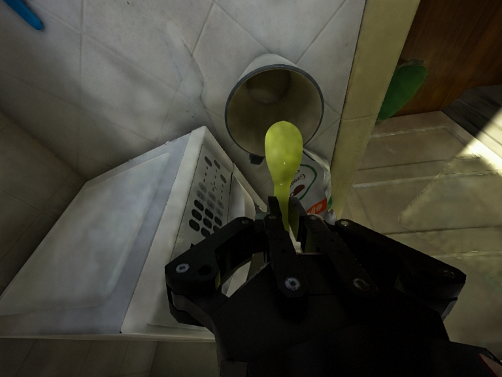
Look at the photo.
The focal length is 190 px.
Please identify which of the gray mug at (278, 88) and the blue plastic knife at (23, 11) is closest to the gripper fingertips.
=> The gray mug
